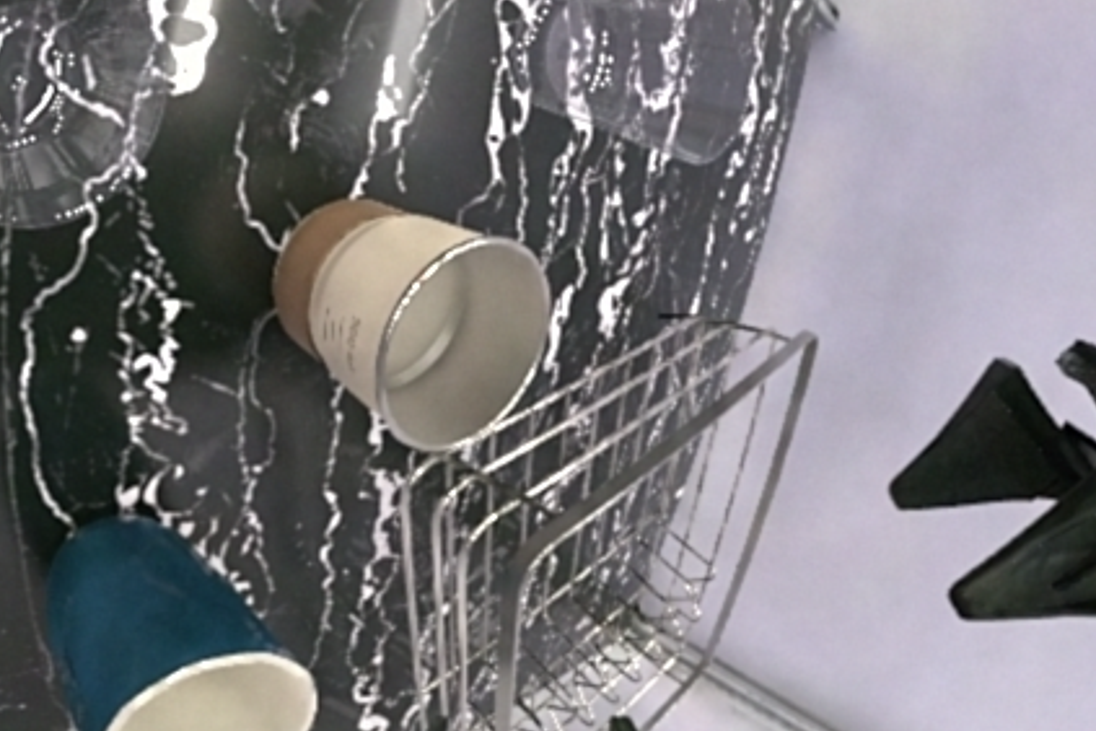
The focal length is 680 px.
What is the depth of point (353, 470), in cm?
32.3
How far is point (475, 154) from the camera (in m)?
0.32
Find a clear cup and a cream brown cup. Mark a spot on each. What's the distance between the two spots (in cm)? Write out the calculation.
Clear cup: at (79, 97), depth ≈ 16.2 cm
Cream brown cup: at (405, 291), depth ≈ 19.8 cm
Offset in the image plane ≈ 11.0 cm
Depth offset = 19.8 - 16.2 = 3.6 cm
Straight-line distance = sqrt(offset in the image plane^2 + depth offset^2) = sqrt(11.0^2 + 3.6^2) = 11.6 cm
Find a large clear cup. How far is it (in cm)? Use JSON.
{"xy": [646, 76], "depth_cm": 25.1}
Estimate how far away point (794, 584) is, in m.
0.66
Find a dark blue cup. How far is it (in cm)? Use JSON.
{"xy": [156, 644], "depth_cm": 16.3}
